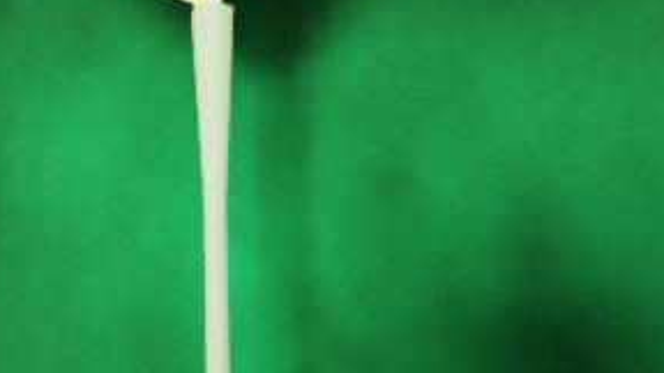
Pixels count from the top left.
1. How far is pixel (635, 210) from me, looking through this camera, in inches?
The depth is 5.9 inches.
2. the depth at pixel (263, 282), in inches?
Pixel (263, 282) sits about 6.0 inches away.
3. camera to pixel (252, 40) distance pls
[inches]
6.6 inches.
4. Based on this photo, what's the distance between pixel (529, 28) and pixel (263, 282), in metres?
Best guess: 0.062 metres.
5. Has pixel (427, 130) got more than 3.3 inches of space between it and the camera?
Yes.
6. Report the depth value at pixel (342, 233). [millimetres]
Roughly 153 millimetres.
